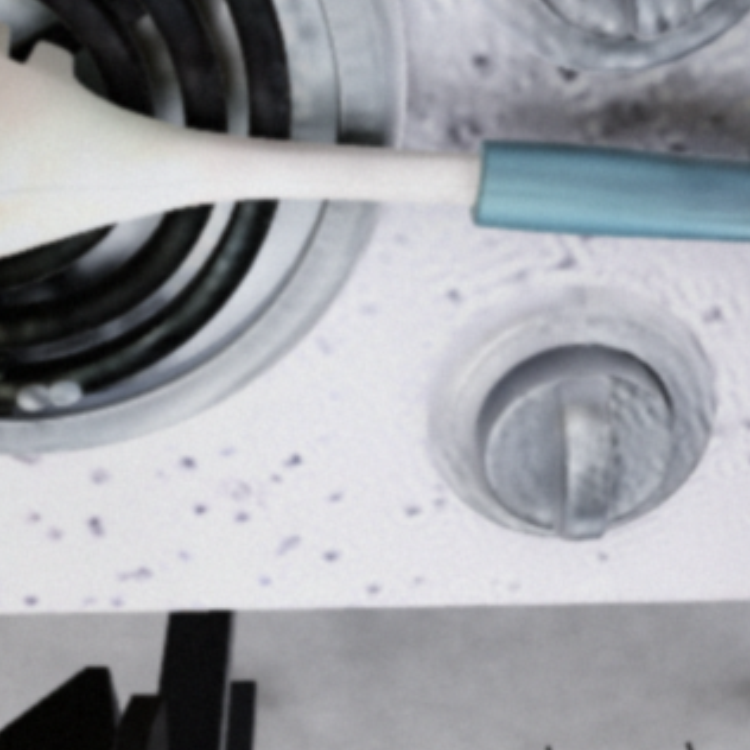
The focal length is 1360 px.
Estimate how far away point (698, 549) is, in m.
0.278
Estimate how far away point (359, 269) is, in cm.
24.1
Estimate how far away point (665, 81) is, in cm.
22.7
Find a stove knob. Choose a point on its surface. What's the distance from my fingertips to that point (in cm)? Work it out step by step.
Where the fingertips would meet: pixel (489, 740), depth: about 11.7 cm
Stove knob: pixel (549, 418), depth: about 24.5 cm
Forward = object depth - fingertip depth = 24.5 - 11.7 = 12.8 cm
Right of the fingertips: about 1.8 cm
Down from the fingertips: about -2.1 cm
Total distance = sqrt(forward^2 + right^2 + down^2) = sqrt(12.8^2 + 1.8^2 + (-2.1)^2) = 13.1 cm
